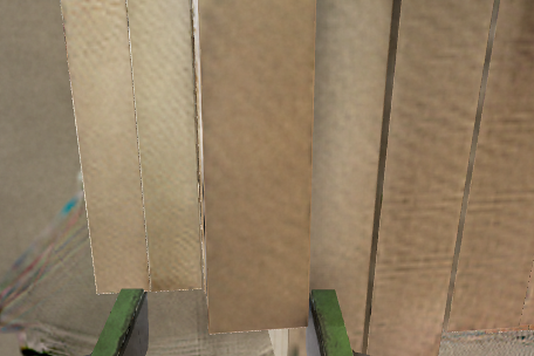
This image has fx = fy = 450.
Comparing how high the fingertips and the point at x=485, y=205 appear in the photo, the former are lower.
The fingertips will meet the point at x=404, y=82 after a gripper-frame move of 5 centimeters to the right, 7 centimeters up and 2 centimeters forward.
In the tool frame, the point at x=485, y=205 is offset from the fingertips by 9 centimeters to the right, 3 centimeters up and 2 centimeters forward.
